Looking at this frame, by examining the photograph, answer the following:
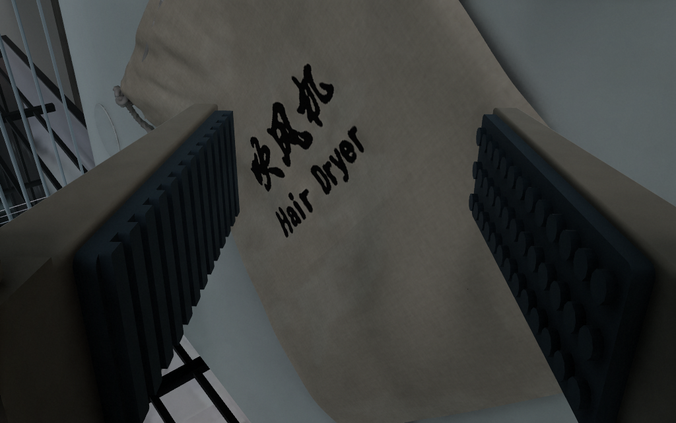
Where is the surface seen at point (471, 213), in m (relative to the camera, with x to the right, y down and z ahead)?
(0.050, 0.001, 0.205)

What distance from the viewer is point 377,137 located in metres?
0.233

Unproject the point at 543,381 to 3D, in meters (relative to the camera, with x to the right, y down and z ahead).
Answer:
(0.080, 0.066, 0.211)

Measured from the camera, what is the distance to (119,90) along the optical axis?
0.398 meters

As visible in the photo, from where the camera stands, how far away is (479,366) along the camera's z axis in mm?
233

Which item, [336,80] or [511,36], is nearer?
[511,36]

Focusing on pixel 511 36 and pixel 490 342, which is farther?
pixel 490 342

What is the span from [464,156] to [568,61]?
0.159ft

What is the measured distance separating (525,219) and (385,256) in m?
0.183

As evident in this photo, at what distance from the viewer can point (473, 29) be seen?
0.181 meters

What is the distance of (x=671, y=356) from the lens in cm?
4.2

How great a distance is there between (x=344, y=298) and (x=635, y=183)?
23.8cm

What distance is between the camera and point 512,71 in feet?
0.592

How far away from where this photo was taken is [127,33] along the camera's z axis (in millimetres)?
437

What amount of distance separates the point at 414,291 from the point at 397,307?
0.017 m

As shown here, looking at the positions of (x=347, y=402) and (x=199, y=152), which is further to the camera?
(x=347, y=402)

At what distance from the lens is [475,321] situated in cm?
22.5

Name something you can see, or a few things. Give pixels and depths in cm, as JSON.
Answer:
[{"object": "round flat disc", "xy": [105, 122], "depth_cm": 56.3}]
